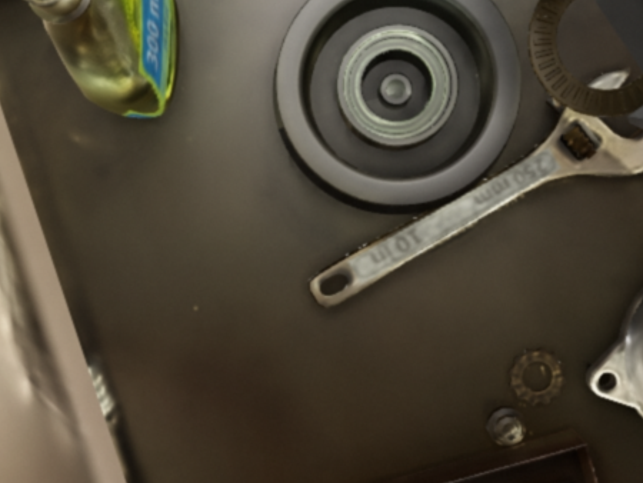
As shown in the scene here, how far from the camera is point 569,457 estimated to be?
465 mm

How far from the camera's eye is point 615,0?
232 millimetres

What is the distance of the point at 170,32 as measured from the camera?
0.437 metres

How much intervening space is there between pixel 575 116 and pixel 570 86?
13.5cm

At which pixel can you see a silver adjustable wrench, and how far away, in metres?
[375, 256], 0.458 metres

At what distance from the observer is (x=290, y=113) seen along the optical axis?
0.415 meters

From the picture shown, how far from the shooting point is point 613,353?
45.2 centimetres

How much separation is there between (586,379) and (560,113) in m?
0.163

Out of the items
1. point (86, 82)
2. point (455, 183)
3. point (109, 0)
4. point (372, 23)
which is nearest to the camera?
point (109, 0)

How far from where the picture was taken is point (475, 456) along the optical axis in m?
0.469

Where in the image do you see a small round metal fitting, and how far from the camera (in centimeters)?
(503, 425), 45.7 centimeters

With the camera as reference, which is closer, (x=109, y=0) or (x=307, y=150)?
(x=109, y=0)

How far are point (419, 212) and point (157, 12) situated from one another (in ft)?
0.605

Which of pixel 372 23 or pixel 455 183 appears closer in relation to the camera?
pixel 455 183

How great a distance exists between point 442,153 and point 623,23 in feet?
0.691

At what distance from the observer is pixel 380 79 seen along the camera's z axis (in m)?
0.448

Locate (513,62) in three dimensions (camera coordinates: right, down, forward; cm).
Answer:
(10.3, -9.7, 40.6)

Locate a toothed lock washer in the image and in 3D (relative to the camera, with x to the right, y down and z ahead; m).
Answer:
(522, 389), at (0.124, 0.091, 0.465)

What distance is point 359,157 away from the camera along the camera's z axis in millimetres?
448

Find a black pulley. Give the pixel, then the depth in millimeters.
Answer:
(386, 75), 447 millimeters

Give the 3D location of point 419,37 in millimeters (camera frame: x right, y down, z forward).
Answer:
(54, -112, 415)
